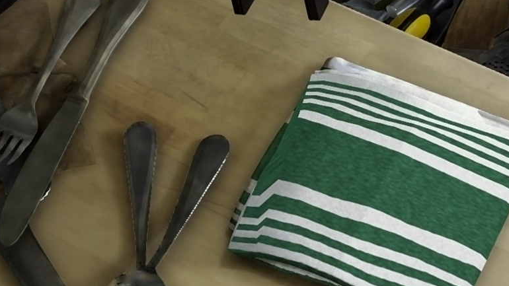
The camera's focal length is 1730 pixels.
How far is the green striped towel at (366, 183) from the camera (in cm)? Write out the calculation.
Actual size ≈ 16.5 cm
Edge pixels: (270, 144), (497, 237)
Size in the image = √((497 - 270)² + (237 - 144)²) = 245 px
Depth = focal length × actual size / size in the image = 1730 × 16.5 / 245 = 116.5 cm
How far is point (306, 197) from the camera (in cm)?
112.7
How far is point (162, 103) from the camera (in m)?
1.193
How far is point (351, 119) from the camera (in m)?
1.170
